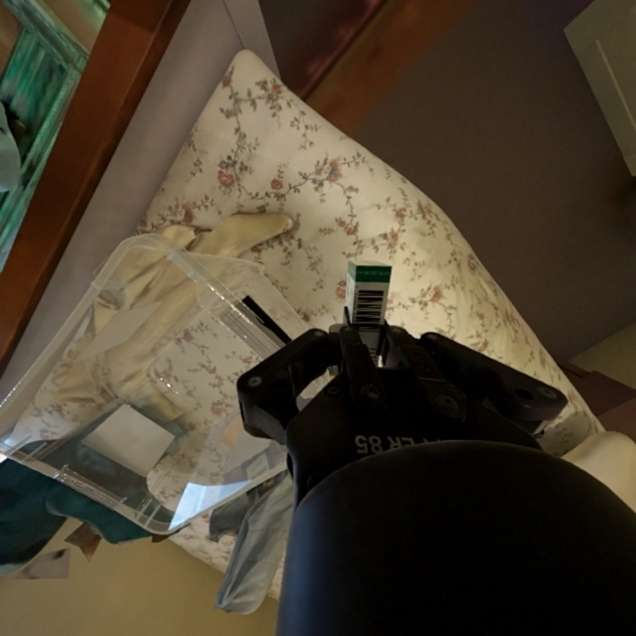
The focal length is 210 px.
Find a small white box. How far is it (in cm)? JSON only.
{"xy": [371, 273], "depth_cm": 12.5}
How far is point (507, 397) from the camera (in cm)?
8.0
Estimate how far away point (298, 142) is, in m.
0.41
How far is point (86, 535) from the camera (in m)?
0.55
